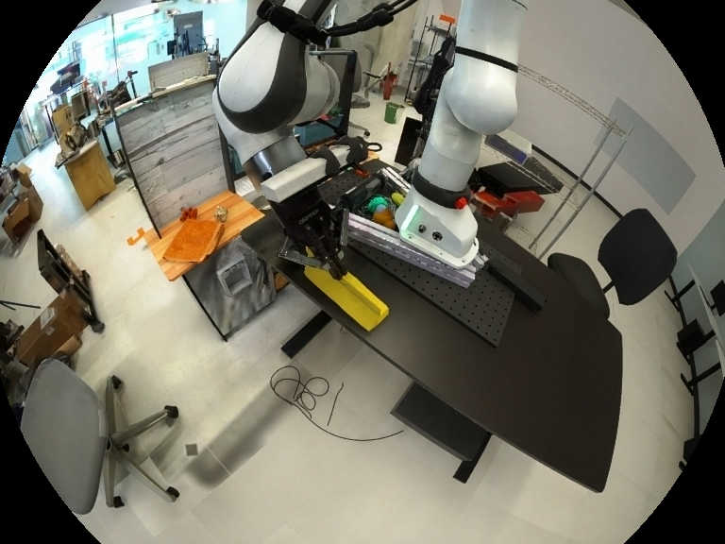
point (x=444, y=476)/the orange towel near (x=186, y=243) closer to camera - the orange towel near (x=186, y=243)
shallower of point (x=311, y=89) and point (x=454, y=426) - point (x=311, y=89)
distance from camera to point (x=336, y=490) - 79.7 cm
depth reading for point (x=248, y=399) - 97.5 cm
depth of point (x=398, y=468) - 88.9 cm
